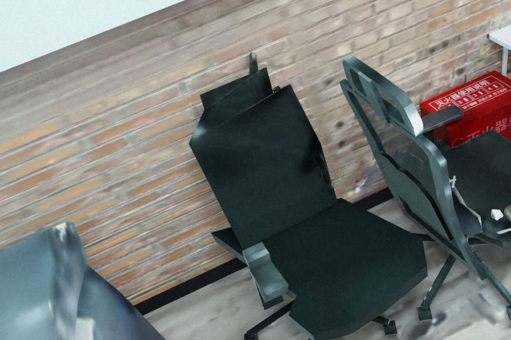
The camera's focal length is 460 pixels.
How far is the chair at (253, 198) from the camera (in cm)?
165.5
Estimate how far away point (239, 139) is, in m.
1.787
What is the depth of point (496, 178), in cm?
186.6
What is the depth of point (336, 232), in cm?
191.2
